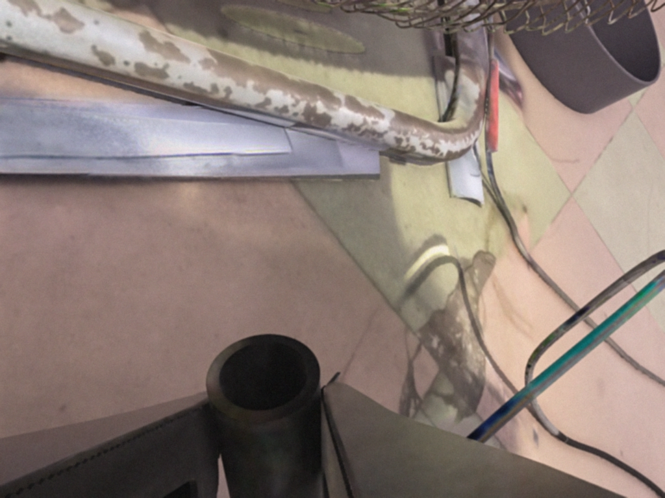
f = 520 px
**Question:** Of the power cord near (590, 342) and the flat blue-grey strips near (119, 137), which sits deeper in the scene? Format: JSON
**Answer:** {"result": "flat blue-grey strips"}

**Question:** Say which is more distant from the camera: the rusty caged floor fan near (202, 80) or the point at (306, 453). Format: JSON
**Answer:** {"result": "rusty caged floor fan near (202, 80)"}

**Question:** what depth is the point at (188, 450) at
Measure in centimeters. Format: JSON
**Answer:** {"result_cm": 7.3}

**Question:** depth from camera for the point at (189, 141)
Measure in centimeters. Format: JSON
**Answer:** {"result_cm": 27.9}

